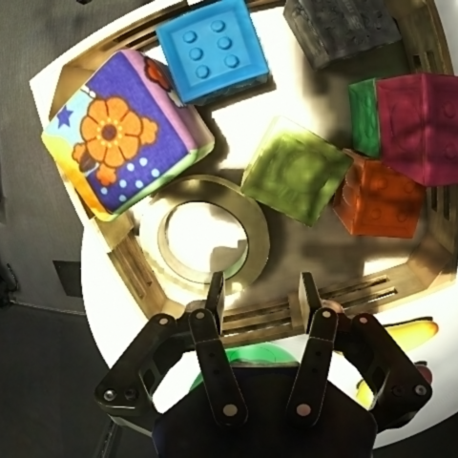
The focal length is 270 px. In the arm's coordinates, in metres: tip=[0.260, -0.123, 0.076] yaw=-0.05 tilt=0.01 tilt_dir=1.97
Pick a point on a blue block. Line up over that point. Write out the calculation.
Blue block: pixel (218, 41)
Where the gripper would land: (260, 245)
Offset right in the image ≈ -0.027 m
Offset up in the image ≈ 0.150 m
Image right, in the arm's axes = (cos(yaw), sin(yaw)) = (cos(-0.05), sin(-0.05)) = (0.999, -0.050)
Image up, in the arm's axes = (-sin(yaw), cos(yaw)) = (0.050, 0.999)
Move = offset right × image right + offset up × image up = -0.027 × (0.999, -0.050) + 0.150 × (0.050, 0.999) = (-0.019, 0.151) m
New position = tip + move = (0.260, -0.123) + (-0.019, 0.151) = (0.241, 0.028) m
Distance to move = √((-0.019)² + 0.151²) = 0.152 m
Already lined up (within 0.02 m)? 0.152 ≥ 0.02, so no
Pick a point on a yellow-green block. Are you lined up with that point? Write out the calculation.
Yellow-green block: pixel (281, 177)
Where the gripper would land: (260, 245)
Offset right in the image ≈ 0.012 m
Offset up in the image ≈ 0.065 m
Image right, in the arm's axes = (cos(yaw), sin(yaw)) = (cos(-0.05), sin(-0.05)) = (0.999, -0.050)
Image up, in the arm's axes = (-sin(yaw), cos(yaw)) = (0.050, 0.999)
Move = offset right × image right + offset up × image up = 0.012 × (0.999, -0.050) + 0.065 × (0.050, 0.999) = (0.015, 0.064) m
New position = tip + move = (0.260, -0.123) + (0.015, 0.064) = (0.275, -0.059) m
Distance to move = √(0.015² + 0.064²) = 0.066 m
Lined up (within 0.02 m)? 0.066 ≥ 0.02, so no
